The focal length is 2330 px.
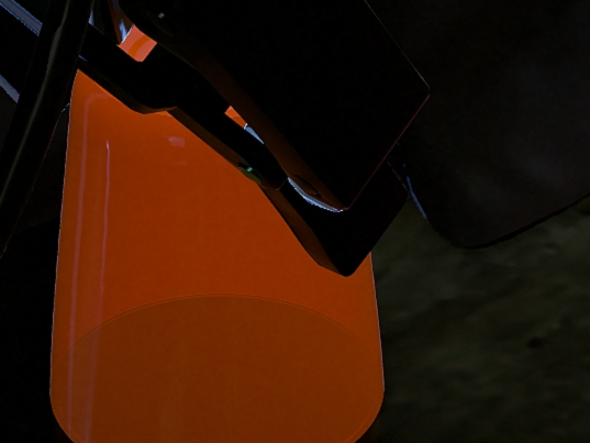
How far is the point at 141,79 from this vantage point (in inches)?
16.12

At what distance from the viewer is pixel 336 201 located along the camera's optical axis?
0.40 metres

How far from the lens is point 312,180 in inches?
15.68

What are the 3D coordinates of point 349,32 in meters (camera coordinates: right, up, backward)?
(0.009, 0.031, -0.388)

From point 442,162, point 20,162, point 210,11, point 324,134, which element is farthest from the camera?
point 442,162

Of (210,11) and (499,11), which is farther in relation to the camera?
(499,11)

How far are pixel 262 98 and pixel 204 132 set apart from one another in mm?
38

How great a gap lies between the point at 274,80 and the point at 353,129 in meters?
0.02

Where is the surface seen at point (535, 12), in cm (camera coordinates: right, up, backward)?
(6.8, 5.9, -66.1)

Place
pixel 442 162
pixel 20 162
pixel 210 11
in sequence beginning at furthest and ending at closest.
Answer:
pixel 442 162 > pixel 210 11 > pixel 20 162

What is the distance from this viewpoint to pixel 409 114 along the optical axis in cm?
40.4

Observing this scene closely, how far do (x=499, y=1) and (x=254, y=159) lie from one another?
0.721 ft

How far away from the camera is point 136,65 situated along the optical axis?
1.343 feet

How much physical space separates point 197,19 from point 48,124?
8.2 centimetres

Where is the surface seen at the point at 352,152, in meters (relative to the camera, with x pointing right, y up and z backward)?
(0.010, 0.012, -0.397)

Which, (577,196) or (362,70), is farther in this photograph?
(577,196)

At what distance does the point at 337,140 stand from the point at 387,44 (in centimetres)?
1.8

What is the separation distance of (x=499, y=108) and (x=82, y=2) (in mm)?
342

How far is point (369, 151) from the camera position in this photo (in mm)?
400

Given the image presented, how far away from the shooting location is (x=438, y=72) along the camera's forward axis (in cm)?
61.3

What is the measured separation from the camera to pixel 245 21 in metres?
0.37

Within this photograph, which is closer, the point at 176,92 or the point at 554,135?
the point at 176,92

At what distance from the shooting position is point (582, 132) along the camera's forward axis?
620 mm
